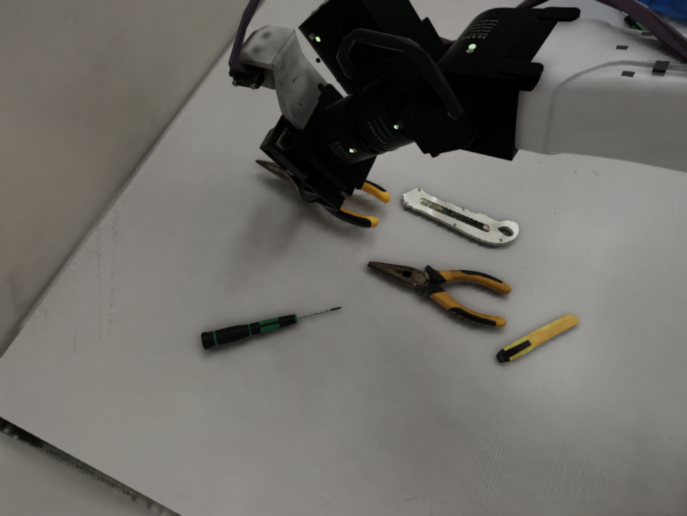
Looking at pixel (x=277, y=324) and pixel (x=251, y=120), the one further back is pixel (x=251, y=120).
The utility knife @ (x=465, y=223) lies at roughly 49.9 cm from the camera.
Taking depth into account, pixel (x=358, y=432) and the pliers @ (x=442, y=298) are 16.4 cm apart.
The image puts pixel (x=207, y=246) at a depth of 47.7 cm.
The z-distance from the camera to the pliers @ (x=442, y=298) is 45.7 cm.
